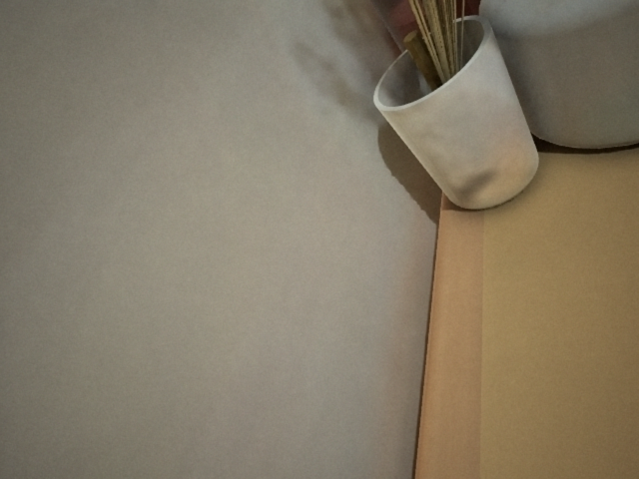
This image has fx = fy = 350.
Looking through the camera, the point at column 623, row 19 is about 9.7 cm away.
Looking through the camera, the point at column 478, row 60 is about 11.1 cm away.
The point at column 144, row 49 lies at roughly 8.9 cm from the camera.
